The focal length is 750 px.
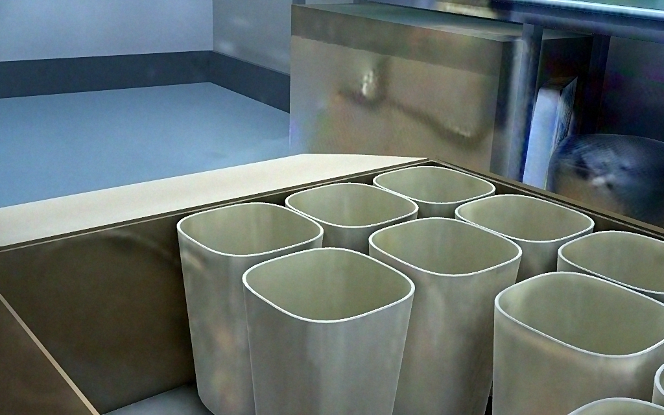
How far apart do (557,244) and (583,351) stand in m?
0.18

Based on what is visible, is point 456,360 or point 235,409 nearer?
point 456,360

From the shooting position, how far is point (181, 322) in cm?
67.1

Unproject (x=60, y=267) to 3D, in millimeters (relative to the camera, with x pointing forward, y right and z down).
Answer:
(584, -211, 47)

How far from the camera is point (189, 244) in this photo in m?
0.59

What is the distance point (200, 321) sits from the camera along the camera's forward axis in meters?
0.61

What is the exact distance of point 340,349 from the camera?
0.48 metres

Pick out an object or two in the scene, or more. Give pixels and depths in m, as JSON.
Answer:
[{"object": "cup", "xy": [349, 349], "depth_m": 0.486}]

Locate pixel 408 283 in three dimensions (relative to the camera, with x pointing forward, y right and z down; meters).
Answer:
(0.533, 0.054, 0.054)

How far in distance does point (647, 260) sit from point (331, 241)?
0.27m

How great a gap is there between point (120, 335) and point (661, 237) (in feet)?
1.52

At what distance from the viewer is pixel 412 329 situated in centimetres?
57.6

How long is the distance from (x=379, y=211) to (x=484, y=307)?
19.0 centimetres

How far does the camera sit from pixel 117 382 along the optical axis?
2.122 feet

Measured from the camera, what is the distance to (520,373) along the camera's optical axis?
0.49 meters

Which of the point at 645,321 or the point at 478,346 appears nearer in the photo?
the point at 645,321

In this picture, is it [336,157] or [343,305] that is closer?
[343,305]

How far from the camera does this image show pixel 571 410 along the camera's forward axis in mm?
467
